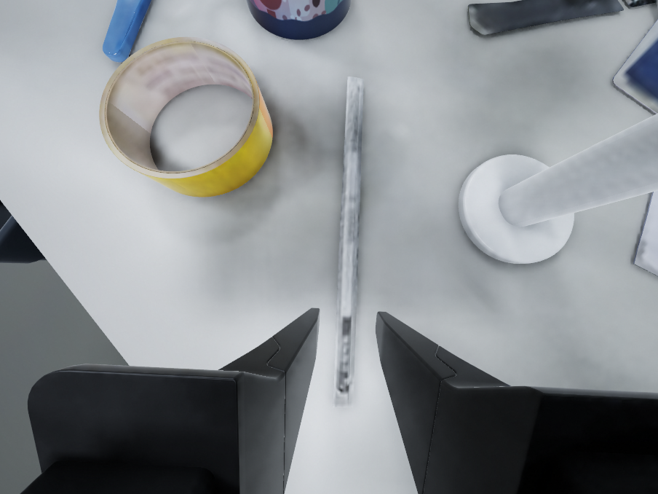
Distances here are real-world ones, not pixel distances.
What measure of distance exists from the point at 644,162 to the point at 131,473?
0.156m

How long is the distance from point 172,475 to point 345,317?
105mm

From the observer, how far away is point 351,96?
0.148 m

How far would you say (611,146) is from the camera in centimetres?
7.9

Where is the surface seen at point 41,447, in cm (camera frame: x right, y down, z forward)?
(-4.1, 2.8, 3.4)

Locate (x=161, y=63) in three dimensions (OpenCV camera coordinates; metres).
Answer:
(-0.102, -0.113, 0.135)

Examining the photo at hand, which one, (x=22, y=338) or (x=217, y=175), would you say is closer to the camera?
(x=217, y=175)

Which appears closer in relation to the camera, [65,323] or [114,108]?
[114,108]

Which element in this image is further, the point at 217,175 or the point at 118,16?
the point at 118,16

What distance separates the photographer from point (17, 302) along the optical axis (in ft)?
3.259

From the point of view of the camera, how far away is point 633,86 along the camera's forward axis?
149mm

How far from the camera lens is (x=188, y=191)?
137mm

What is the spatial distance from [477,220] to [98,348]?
1.408 m

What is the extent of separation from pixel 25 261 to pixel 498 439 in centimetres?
69.2

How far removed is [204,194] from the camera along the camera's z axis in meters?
0.144

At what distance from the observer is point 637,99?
14.8 cm

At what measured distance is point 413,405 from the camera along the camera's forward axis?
0.064m
